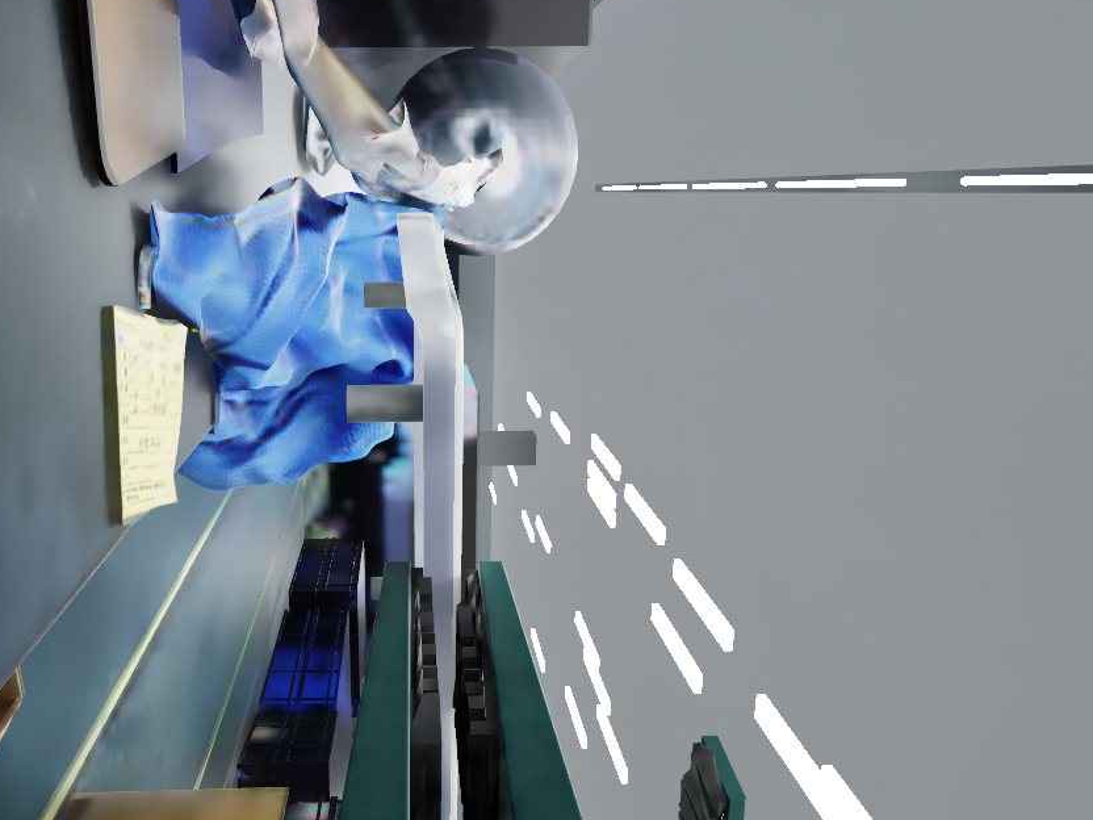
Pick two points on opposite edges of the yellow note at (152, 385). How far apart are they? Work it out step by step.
True span ≈ 10.6 cm
Edge pixels: (150, 315), (158, 506)
Span in the image = √((158 - 150)² + (506 - 315)²) = 191 px
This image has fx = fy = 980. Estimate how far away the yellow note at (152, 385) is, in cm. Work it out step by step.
Distance from the camera = focal length × true span / span in the image = 980 × 10.6 / 191 = 54.4 cm
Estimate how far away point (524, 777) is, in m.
0.11
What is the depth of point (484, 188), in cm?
126.3
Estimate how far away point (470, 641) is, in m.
0.14
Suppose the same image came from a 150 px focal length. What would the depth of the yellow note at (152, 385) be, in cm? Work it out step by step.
Distance from the camera = focal length × true span / span in the image = 150 × 10.6 / 191 = 8.3 cm
